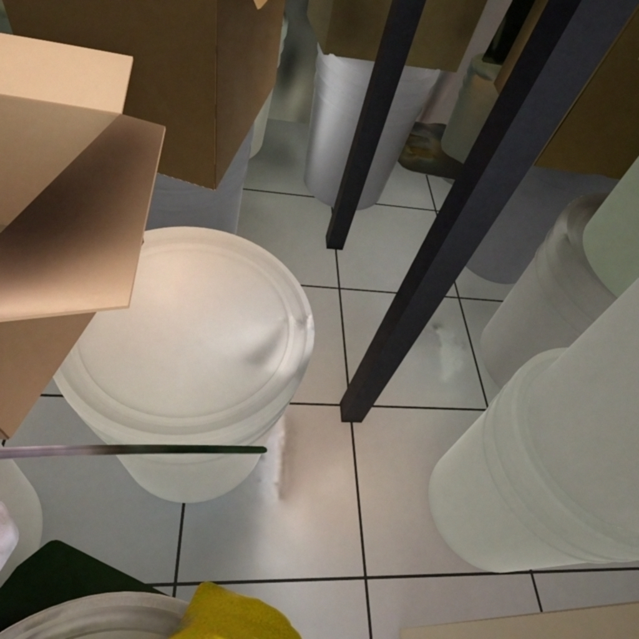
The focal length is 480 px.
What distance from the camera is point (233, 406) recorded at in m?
0.54

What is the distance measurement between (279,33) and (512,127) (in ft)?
1.84

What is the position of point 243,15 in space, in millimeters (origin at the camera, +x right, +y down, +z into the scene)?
(-94, -378, 595)

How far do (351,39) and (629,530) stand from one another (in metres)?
0.97

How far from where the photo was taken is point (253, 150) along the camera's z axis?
4.363 feet

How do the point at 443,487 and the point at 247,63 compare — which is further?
the point at 443,487

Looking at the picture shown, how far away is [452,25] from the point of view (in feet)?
3.20

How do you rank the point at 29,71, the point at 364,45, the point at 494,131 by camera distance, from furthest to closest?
the point at 364,45 → the point at 29,71 → the point at 494,131

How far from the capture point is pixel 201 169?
26.69 inches

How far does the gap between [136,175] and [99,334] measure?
224 mm

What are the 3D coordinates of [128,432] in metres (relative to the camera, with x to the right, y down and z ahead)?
(-0.199, 0.117, 0.497)

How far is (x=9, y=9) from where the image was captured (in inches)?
21.87

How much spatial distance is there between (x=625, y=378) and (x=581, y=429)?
8.9 cm

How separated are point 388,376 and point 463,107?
0.88 meters

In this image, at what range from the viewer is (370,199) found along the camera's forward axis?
1291 mm

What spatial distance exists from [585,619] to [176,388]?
44.0 cm

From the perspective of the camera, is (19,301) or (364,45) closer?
(19,301)

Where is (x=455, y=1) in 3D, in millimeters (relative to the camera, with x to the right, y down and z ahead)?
(268, -624, 938)

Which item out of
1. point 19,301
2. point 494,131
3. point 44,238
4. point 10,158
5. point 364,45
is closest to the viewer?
point 19,301

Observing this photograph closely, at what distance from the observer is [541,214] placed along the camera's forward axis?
1.04 meters

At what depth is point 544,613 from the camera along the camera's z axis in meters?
0.43

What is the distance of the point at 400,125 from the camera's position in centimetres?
109.3

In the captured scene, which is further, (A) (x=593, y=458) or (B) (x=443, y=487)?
(B) (x=443, y=487)
